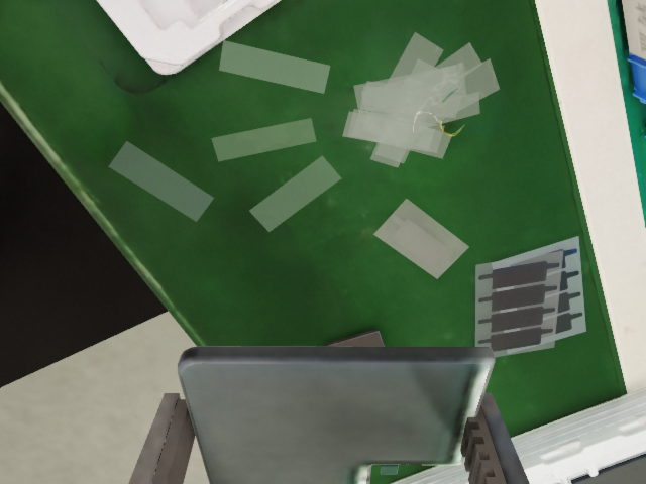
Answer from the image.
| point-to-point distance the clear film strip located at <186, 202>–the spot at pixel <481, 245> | 0.209m. |
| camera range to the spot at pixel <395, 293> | 0.400m. |
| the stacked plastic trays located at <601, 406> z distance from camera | 0.481m. |
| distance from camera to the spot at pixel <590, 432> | 0.464m. |
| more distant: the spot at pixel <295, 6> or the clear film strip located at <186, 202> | The clear film strip located at <186, 202>. |
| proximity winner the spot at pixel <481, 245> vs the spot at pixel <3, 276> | The spot at pixel <481, 245>. |
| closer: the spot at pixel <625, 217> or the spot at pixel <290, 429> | The spot at pixel <290, 429>. |
